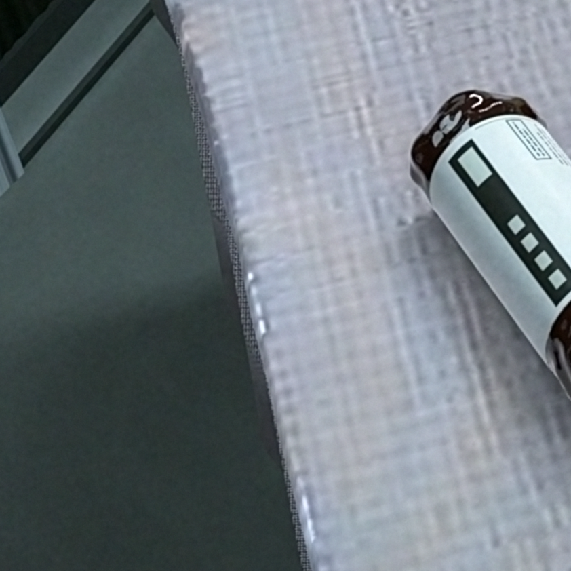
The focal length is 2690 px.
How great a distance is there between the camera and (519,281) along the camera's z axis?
3.431 ft

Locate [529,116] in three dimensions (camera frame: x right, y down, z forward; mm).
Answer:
(100, -69, 1108)

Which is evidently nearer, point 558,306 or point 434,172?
point 558,306

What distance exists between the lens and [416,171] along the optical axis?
3.662 ft

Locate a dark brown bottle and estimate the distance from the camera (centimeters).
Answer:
(560, 273), 103.0 centimeters

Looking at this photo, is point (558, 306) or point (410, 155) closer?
point (558, 306)

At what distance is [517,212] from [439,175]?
0.053 metres

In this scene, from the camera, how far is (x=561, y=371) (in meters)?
1.023

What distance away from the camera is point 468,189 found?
1.081 m

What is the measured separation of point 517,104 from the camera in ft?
3.635

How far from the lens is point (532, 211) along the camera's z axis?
1054 millimetres

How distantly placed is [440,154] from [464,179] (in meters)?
0.021

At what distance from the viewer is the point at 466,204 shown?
1080 millimetres

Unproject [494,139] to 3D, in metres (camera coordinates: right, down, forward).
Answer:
(0.084, -0.059, 1.088)

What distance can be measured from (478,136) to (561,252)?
0.079 meters

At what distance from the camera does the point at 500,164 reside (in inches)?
42.41

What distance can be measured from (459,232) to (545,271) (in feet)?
0.208

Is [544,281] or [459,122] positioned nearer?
[544,281]
